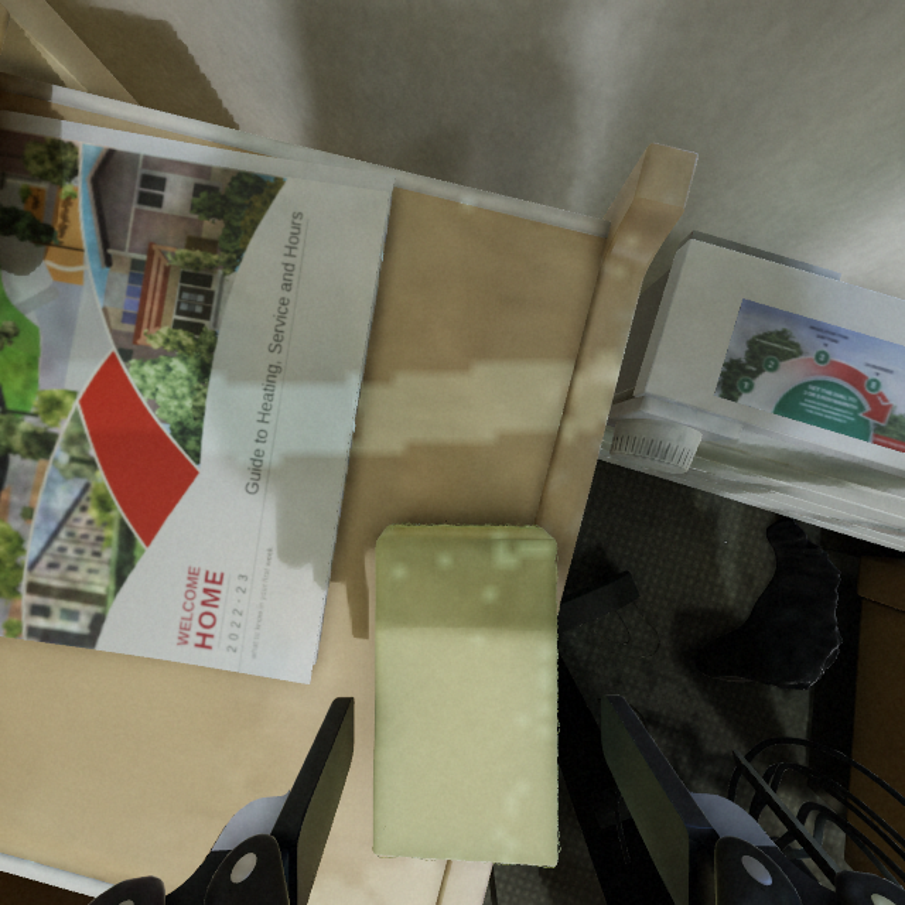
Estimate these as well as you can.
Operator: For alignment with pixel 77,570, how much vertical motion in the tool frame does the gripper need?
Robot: About 4.5 cm up.
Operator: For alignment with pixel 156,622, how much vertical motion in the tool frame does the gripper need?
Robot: About 2.1 cm up.
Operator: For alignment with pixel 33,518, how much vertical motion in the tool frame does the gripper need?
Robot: About 6.7 cm up.
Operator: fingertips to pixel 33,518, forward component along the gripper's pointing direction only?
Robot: 0.8 cm forward.
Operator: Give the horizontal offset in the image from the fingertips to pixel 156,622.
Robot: About 13.9 cm left, I think.
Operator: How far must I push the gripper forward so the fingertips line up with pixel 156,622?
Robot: About 0.9 cm, forward only.
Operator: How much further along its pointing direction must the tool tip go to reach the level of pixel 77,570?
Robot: Estimated 0.8 cm.
